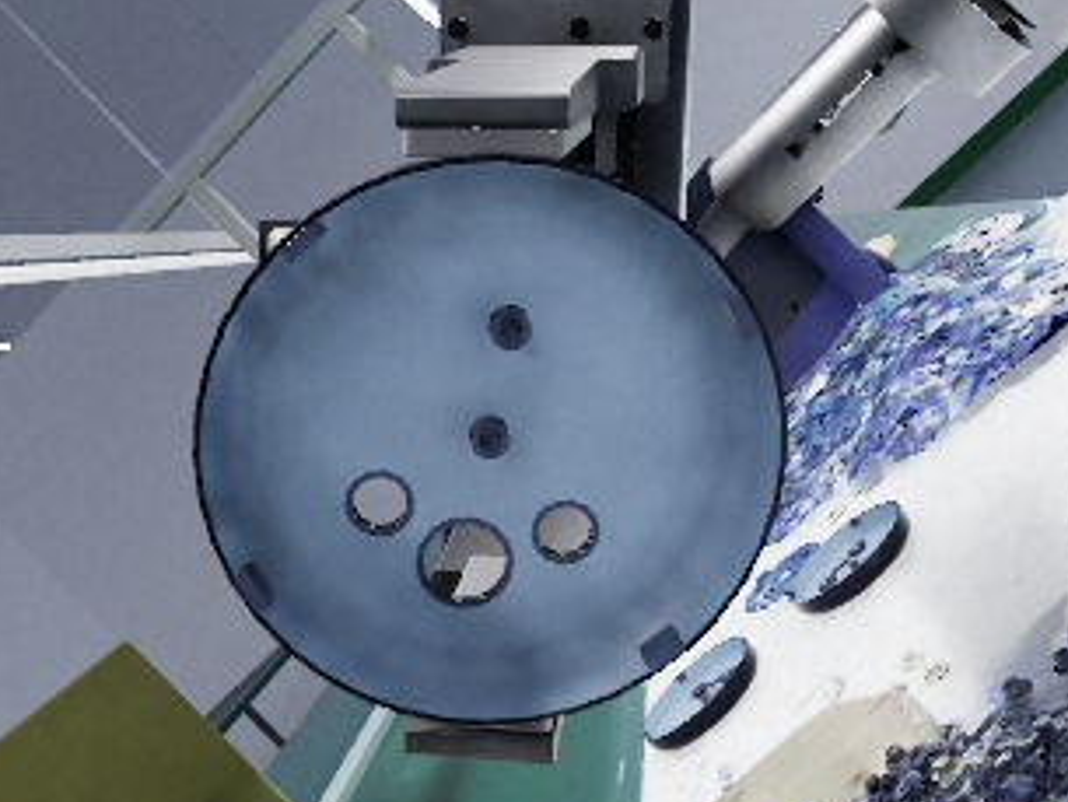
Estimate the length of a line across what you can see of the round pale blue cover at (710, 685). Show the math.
Physical size ≈ 6.3 cm
Edges: (651, 745), (752, 644)
Size in pixels = √((752 - 651)² + (745 - 644)²) = 143 px
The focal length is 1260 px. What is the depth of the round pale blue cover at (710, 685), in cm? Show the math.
Distance = focal length × physical size / size in pixels = 1260 × 6.3 / 143 = 55.5 cm
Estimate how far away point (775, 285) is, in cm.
42.4
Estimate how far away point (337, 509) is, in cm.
14.9
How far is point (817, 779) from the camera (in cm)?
41.4
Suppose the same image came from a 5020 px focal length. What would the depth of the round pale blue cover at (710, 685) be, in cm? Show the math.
Distance = focal length × physical size / size in pixels = 5020 × 6.3 / 143 = 221.2 cm
